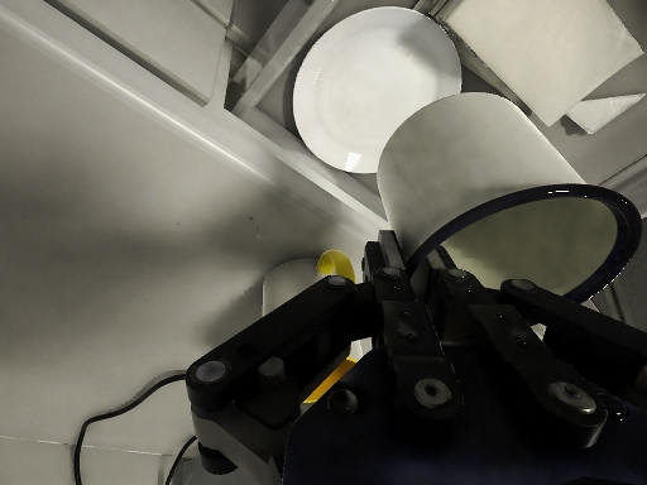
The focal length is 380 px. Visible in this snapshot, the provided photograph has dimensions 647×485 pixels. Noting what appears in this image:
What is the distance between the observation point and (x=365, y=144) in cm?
47.7

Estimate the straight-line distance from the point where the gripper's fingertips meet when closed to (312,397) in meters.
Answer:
0.207

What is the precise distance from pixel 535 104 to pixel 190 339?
45.5 centimetres

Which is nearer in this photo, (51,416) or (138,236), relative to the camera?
(138,236)

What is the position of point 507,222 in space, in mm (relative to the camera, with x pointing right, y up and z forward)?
(100, 11, 206)

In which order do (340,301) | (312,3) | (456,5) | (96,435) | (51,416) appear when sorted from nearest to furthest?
1. (340,301)
2. (312,3)
3. (456,5)
4. (51,416)
5. (96,435)

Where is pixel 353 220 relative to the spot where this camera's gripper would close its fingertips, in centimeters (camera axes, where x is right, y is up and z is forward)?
(-0.7, 2.3, 16.1)

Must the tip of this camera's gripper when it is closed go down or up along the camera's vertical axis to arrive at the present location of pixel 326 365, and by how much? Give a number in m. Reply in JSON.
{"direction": "down", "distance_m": 0.033}

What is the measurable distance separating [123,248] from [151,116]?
0.122 metres

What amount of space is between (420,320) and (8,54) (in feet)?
0.797

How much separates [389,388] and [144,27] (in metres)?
0.310

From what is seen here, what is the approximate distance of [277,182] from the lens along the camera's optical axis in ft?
0.903

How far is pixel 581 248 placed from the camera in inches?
6.42

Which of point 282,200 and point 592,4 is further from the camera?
point 592,4

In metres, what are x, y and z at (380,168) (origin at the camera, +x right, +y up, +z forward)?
(0.029, 0.038, 0.192)

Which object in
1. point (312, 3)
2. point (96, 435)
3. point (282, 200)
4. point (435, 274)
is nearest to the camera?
point (435, 274)

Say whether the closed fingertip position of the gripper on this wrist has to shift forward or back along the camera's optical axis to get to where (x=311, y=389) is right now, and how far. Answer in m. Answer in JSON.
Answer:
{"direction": "back", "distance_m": 0.059}

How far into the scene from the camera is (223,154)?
0.252m

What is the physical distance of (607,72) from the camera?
0.400m

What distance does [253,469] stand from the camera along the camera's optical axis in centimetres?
7.6

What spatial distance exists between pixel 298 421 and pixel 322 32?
39.6cm

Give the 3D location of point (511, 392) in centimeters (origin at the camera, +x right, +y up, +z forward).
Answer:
(3.9, -3.1, 7.8)

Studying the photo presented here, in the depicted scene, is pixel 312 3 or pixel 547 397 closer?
pixel 547 397

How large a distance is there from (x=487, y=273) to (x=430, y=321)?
4.75 inches

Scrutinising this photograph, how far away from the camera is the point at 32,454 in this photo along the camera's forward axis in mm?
537

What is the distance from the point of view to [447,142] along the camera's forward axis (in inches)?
6.07

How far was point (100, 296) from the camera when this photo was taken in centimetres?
33.9
